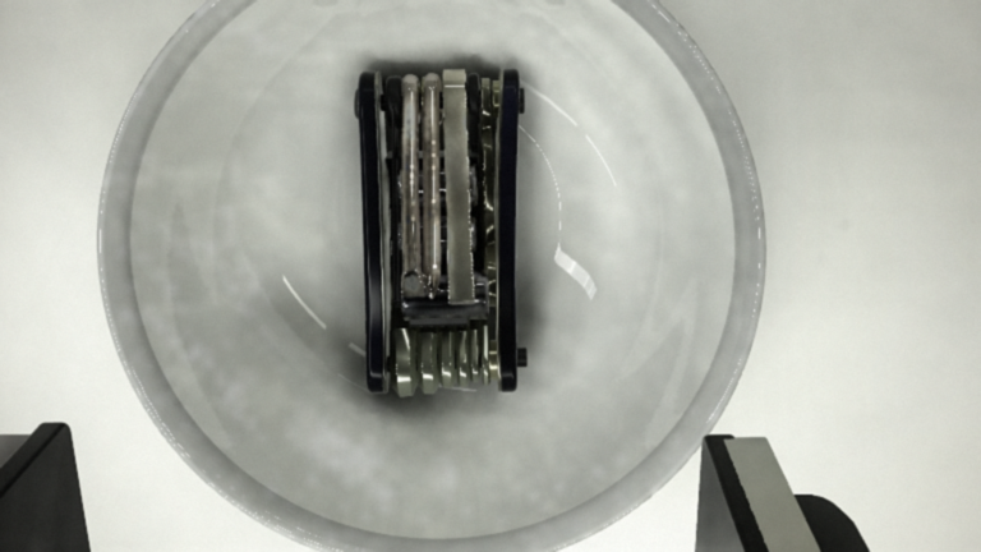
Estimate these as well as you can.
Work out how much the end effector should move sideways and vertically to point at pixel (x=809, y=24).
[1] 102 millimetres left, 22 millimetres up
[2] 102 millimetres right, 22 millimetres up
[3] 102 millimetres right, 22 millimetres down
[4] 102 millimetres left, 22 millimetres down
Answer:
2
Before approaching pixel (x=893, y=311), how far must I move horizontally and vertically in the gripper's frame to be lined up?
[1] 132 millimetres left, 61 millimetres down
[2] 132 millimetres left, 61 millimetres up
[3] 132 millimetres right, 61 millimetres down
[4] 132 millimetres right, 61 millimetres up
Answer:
3
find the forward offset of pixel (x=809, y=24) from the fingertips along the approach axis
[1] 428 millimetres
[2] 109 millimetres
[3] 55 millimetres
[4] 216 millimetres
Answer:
4
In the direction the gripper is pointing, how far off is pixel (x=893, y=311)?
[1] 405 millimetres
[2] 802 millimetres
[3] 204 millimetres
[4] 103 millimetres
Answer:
3
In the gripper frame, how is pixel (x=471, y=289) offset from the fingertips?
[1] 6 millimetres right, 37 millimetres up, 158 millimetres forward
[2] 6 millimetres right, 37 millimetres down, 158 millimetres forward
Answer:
2
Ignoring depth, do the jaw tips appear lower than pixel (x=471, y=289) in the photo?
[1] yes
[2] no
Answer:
1
